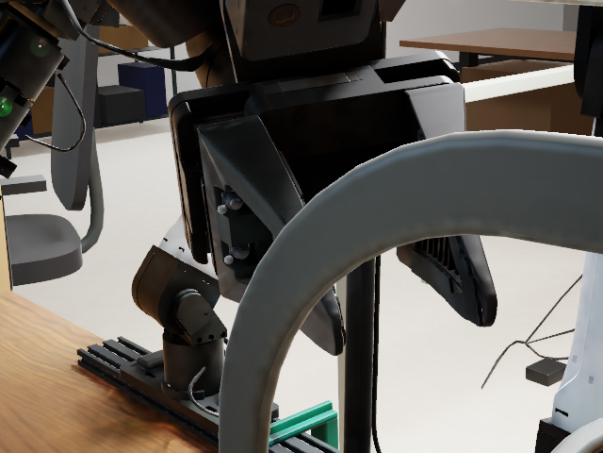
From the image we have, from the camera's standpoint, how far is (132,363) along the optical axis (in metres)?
1.120

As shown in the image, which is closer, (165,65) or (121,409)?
(165,65)

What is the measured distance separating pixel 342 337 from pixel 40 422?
0.838 m

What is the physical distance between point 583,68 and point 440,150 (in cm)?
46.5

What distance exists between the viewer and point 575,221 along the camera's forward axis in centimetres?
17.2

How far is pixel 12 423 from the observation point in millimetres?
1059

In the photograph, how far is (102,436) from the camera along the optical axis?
1025mm

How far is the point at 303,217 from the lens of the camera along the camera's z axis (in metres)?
0.206

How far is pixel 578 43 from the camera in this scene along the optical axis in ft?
2.034

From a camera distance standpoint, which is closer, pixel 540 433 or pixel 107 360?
pixel 540 433

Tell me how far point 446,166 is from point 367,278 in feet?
2.115

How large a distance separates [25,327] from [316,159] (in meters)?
1.046

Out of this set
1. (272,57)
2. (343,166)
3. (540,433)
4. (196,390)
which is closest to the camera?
(272,57)

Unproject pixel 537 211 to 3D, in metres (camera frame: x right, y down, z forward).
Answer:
(0.041, -0.003, 0.175)

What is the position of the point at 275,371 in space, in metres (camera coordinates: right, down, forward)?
(-0.006, 0.031, 0.220)

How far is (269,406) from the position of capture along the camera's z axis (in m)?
0.224

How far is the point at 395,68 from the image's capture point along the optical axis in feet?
1.169
